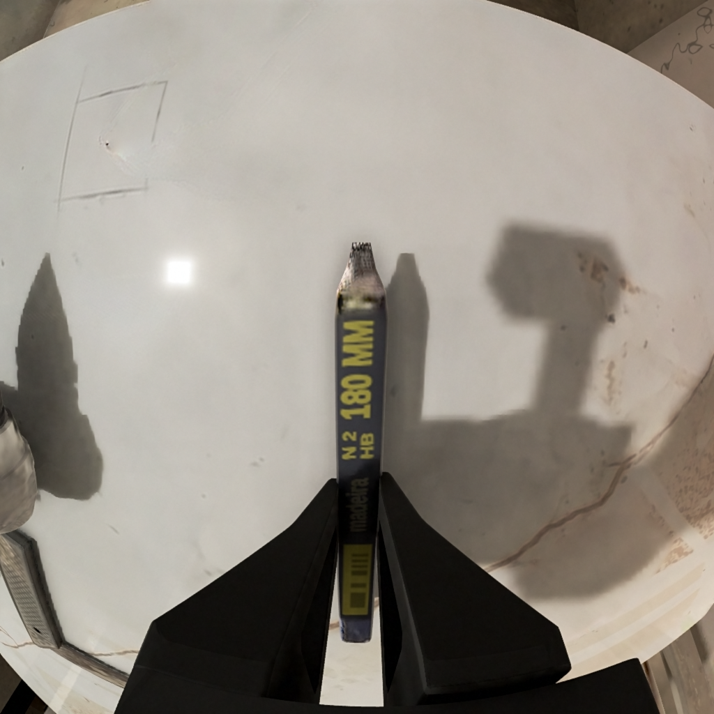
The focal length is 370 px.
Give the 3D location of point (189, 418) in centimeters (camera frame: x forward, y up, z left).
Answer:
(12.8, -2.3, 6.3)

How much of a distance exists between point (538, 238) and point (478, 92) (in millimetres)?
58

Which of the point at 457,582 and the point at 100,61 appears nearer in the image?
the point at 457,582

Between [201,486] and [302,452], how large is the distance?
0.154 ft

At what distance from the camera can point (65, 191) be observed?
0.351 feet

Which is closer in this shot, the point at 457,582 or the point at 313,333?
the point at 457,582

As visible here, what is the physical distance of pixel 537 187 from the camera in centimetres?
11.2

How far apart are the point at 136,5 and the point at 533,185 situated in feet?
0.61

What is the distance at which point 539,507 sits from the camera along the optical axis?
14.1 cm

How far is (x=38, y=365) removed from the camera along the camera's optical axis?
0.12m

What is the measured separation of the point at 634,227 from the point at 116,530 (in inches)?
10.67

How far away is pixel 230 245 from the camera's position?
4.54 inches

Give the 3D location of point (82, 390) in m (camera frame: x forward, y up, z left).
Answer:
(0.125, -0.014, 0.115)

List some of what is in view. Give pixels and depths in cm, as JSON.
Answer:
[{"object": "metal try square", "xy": [22, 563], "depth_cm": 13.9}]

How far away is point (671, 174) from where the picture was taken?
0.357ft

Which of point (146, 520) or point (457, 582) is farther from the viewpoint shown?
point (146, 520)

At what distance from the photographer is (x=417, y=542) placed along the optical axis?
6.2cm

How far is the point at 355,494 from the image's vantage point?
0.331 feet
